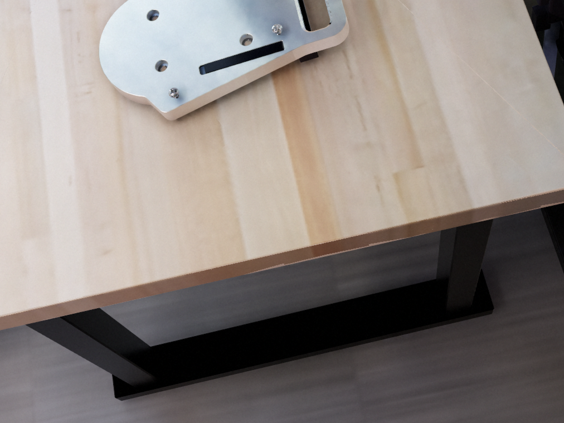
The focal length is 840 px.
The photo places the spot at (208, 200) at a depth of 0.897 m.
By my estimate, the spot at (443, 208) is 0.857 m from the camera.
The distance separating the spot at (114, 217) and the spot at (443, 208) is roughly 0.348 m.
